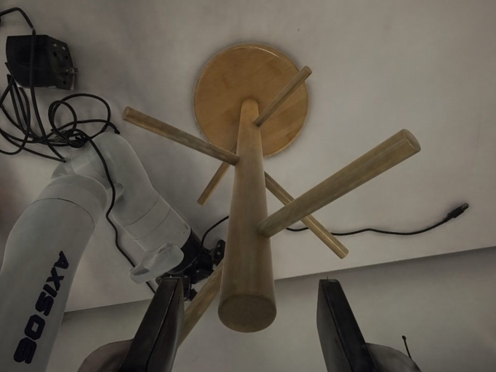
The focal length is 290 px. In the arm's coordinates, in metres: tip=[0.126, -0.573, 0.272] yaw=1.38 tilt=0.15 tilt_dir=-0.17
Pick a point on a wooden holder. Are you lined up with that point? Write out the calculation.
Wooden holder: at (233, 87)
Spot straight below the gripper: (249, 102)
Offset right in the picture: about -0.021 m
Offset up in the picture: about 0.020 m
Picture right, in the arm's axes = (cos(yaw), sin(yaw)) = (cos(1.38), sin(1.38)) = (0.190, 0.982)
Picture up, in the arm's axes = (-sin(yaw), cos(yaw)) = (-0.982, 0.190)
Move = offset right * picture right + offset up * picture up = -0.021 * (0.190, 0.982) + 0.020 * (-0.982, 0.190) = (-0.024, -0.017) m
Goal = tip + move = (0.126, -0.573) + (-0.024, -0.017) = (0.102, -0.590) m
Distance to move = sqrt((-0.024)^2 + (-0.017)^2) = 0.029 m
Lined up (within 0.02 m)? 0.029 >= 0.02, so no
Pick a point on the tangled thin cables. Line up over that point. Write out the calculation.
Tangled thin cables: at (68, 136)
Spot straight below the gripper: (249, 102)
Offset right in the picture: about -0.239 m
Offset up in the picture: about -0.035 m
Picture right, in the arm's axes = (cos(yaw), sin(yaw)) = (cos(1.38), sin(1.38)) = (0.190, 0.982)
Picture up, in the arm's axes = (-sin(yaw), cos(yaw)) = (-0.982, 0.190)
Move = offset right * picture right + offset up * picture up = -0.239 * (0.190, 0.982) + (-0.035) * (-0.982, 0.190) = (-0.011, -0.241) m
Goal = tip + move = (0.126, -0.573) + (-0.011, -0.241) = (0.115, -0.814) m
Distance to move = sqrt((-0.011)^2 + (-0.241)^2) = 0.241 m
Already lined up (within 0.02 m)? 0.241 >= 0.02, so no
